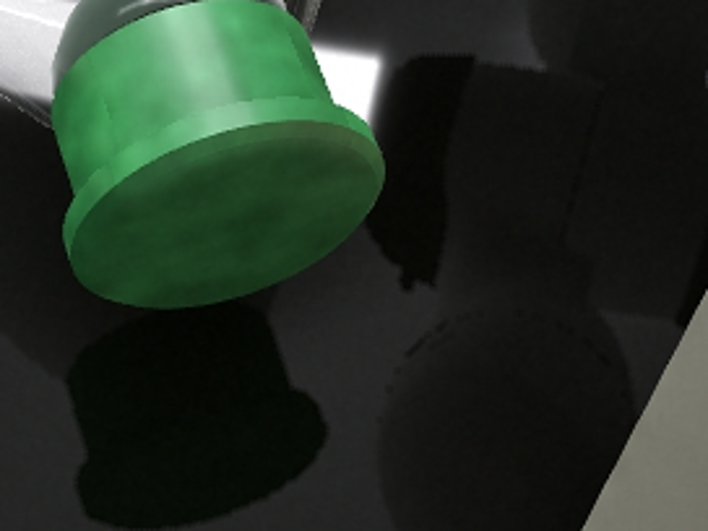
camera range to the spot at pixel <696, 204>:
8 inches
deeper object, the spot at pixel <298, 84> vs the spot at pixel <464, 175>:
The spot at pixel <464, 175>
depth at the spot at pixel <449, 279>:
8 inches
camera-to-spot at pixel <217, 214> distance:
7 inches
Euclidean distance the spot at pixel <217, 214> to the spot at pixel <464, 175>:
2 inches
the spot at pixel <402, 209> z distance from camera:
8 inches
the spot at pixel <201, 485> distance from lens:
8 inches
